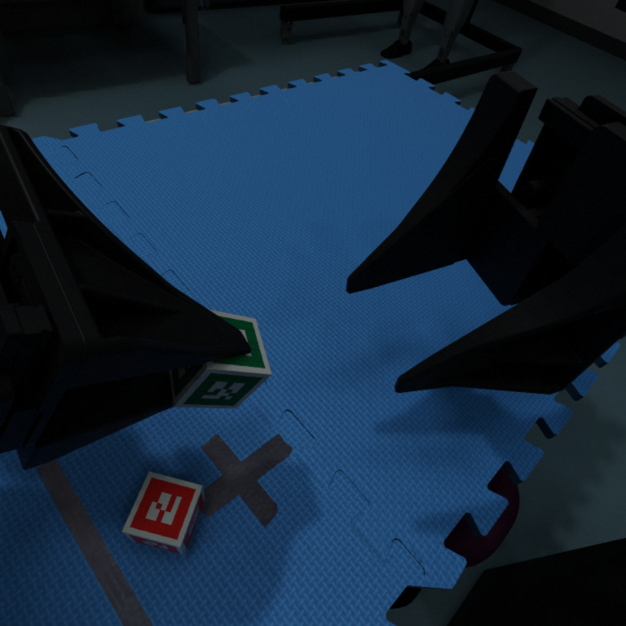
The spot at pixel (500, 162) — depth? [inches] The camera is 7.7 inches from the spot at pixel (500, 162).
Looking at this photo, what's the depth of the spot at pixel (56, 275)? [inches] I'd estimate 4.7 inches.
Measure how far the red cube located at (158, 513) and the spot at pixel (545, 434) are from each other. [inches] About 12.0 inches, straight-line.
Compared with the spot at pixel (368, 326), is the red cube located at (158, 513) closer to the camera? yes
What depth would a depth sensor at the camera report for the spot at pixel (125, 156)? [inches] It's 18.4 inches away.
Which object lies further away from the lens, the spot at pixel (521, 572) or the spot at pixel (545, 434)? The spot at pixel (521, 572) is the more distant one.
What's the distance from my viewpoint to the spot at pixel (49, 103)? [inches] The spot at pixel (49, 103) sits about 54.1 inches away.
